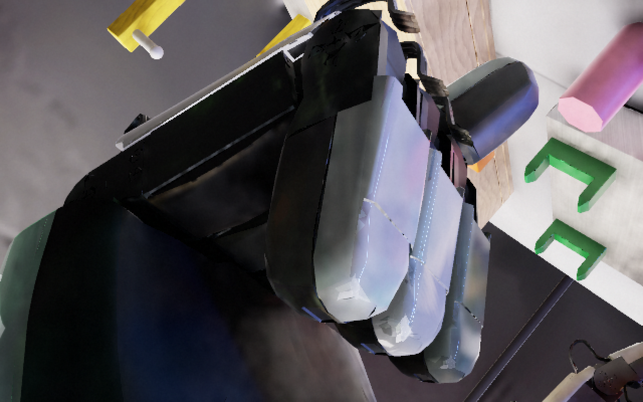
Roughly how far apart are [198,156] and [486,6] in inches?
8.39

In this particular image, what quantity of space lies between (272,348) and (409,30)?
0.202 ft

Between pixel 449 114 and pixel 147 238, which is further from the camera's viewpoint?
pixel 449 114

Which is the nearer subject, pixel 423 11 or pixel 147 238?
pixel 147 238

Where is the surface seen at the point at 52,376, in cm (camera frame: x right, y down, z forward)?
(-3.5, 2.3, 7.1)

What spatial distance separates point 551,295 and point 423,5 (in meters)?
0.693

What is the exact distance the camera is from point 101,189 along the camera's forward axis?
0.340 ft

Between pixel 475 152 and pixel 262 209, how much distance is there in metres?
0.077

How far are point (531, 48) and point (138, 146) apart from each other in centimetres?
22.1

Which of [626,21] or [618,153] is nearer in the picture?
[626,21]

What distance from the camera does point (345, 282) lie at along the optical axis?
64 mm

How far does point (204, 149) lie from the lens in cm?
9.3

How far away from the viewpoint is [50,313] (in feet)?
0.256

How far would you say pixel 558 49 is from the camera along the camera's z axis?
253 mm

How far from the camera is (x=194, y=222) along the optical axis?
9.9 cm

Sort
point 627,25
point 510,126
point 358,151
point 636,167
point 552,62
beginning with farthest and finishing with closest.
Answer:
point 552,62
point 636,167
point 627,25
point 510,126
point 358,151

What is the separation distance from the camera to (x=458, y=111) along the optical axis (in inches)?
5.96

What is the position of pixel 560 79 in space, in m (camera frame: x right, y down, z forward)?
(0.117, -0.059, 0.270)

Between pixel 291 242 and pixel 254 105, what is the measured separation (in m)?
0.031

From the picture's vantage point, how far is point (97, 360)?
7.1 cm

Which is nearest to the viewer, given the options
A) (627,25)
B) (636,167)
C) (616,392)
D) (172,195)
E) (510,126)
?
(172,195)

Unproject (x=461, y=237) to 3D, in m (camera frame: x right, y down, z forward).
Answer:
(0.026, 0.007, 0.103)

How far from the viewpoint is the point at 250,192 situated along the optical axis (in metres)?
0.094
